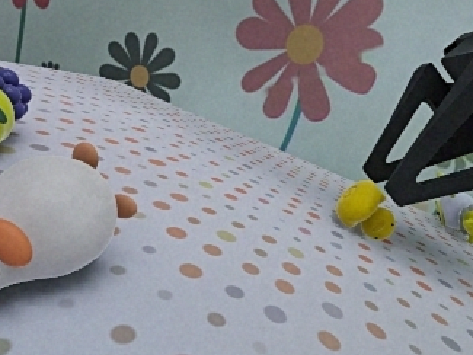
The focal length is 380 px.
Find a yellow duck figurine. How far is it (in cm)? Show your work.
Pixel: (366, 198)
Edges: (346, 190), (389, 234)
Span in pixels = sqrt((389 - 346)^2 + (234 - 190)^2) = 62 px
True span: about 3.7 cm
Distance = focal length * true span / span in pixels = 380 * 3.7 / 62 = 22.7 cm
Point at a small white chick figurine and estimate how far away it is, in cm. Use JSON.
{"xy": [73, 210], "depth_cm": 7.9}
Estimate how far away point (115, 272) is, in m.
0.101
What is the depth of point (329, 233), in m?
0.208
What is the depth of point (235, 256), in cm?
13.7
